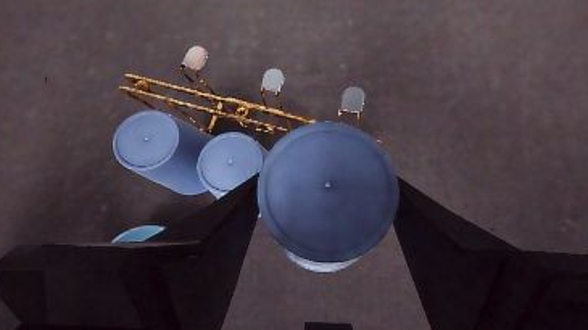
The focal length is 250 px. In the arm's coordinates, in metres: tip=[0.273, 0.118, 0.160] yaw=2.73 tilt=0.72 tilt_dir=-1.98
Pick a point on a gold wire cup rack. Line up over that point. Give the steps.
Gold wire cup rack: at (274, 78)
Where the gripper would land: (324, 193)
Gap right in the image ≈ -0.048 m
Gap up in the image ≈ 0.107 m
Image right, in the arm's axes = (cos(yaw), sin(yaw)) = (cos(2.73), sin(2.73)) = (-0.916, 0.400)
Image up, in the arm's axes = (-sin(yaw), cos(yaw)) = (-0.400, -0.916)
Move = gap right · image right + gap up · image up = -0.048 · (-0.916, 0.400) + 0.107 · (-0.400, -0.916) = (0.001, -0.117) m
Goal = tip + move = (0.273, 0.118) + (0.001, -0.117) = (0.274, 0.001) m
Length of the move = √(0.001² + (-0.117)²) = 0.117 m
Already lined up (within 0.02 m)? 0.117 ≥ 0.02, so no
